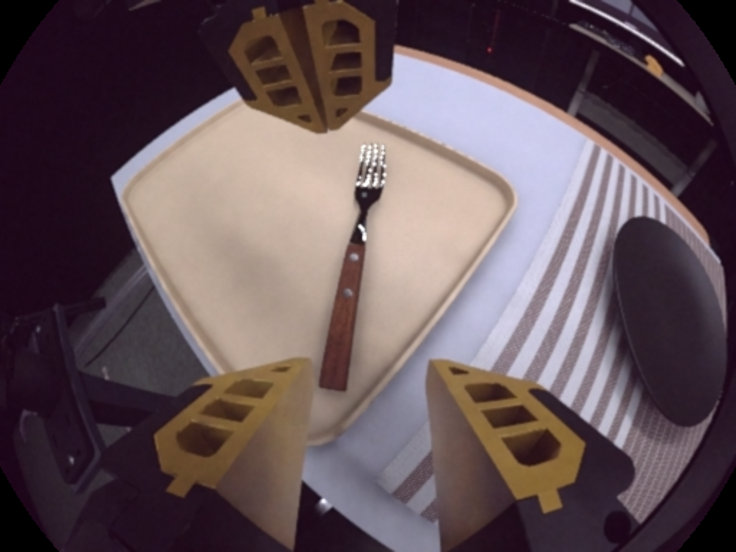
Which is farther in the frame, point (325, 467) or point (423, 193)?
point (423, 193)

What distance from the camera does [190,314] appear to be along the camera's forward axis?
18.1cm

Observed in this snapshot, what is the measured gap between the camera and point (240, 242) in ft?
0.700

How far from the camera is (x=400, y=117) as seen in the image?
0.294 meters

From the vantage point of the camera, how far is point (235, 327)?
18.0 centimetres

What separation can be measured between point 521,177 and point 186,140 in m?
0.402

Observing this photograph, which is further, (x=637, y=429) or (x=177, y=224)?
(x=177, y=224)

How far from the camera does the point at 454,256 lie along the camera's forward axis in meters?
0.200

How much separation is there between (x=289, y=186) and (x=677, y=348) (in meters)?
0.391

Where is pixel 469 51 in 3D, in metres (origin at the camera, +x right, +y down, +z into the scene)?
(0.549, -1.219, 1.141)

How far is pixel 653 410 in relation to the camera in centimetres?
13.0

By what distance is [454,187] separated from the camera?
0.762 ft

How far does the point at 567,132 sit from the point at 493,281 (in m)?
0.288

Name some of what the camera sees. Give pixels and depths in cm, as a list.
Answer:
- fork (351, 268): 18.5 cm
- black plate (644, 255): 18.1 cm

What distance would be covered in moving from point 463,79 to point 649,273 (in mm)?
368

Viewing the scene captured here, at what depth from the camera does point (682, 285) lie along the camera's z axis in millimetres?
166

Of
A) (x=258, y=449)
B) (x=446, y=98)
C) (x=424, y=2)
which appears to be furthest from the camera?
(x=424, y=2)

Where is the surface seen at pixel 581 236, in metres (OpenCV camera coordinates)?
(0.195, -0.036, 0.208)
